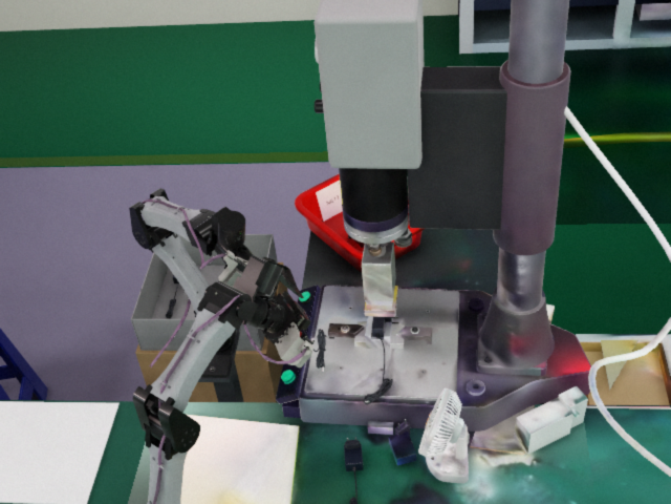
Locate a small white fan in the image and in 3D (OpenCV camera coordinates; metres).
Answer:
(446, 455), at (0.240, 0.441, 1.989)

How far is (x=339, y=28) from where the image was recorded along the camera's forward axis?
1.561 meters

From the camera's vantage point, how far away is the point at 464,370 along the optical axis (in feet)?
6.861

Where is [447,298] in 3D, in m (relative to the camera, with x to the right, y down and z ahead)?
(0.275, 0.115, 2.254)

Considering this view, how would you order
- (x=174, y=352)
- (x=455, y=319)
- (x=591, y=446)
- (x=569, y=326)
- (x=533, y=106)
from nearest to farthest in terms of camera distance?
(x=533, y=106) < (x=591, y=446) < (x=455, y=319) < (x=174, y=352) < (x=569, y=326)

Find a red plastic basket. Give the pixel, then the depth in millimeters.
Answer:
[326,233], 2466 millimeters

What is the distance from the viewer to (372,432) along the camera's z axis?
207.5cm

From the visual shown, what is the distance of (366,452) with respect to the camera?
6.713ft

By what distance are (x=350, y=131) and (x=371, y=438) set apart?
74.6 cm

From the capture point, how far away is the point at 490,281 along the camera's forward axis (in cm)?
241.6

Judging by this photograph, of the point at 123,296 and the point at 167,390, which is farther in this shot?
the point at 123,296

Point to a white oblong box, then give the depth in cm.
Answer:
(553,427), 198.1 cm

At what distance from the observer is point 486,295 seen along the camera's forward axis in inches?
89.08

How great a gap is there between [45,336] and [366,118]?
7.213 ft

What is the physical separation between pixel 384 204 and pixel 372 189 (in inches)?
1.81

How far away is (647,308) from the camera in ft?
10.884

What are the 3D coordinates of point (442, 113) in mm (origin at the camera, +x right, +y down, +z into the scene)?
(198, -253, 1683)

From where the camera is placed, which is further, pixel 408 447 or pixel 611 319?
pixel 611 319

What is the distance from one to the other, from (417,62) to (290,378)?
0.844 metres

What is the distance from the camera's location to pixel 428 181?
1.791 metres

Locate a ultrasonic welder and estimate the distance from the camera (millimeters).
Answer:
(367, 195), 1809 millimeters
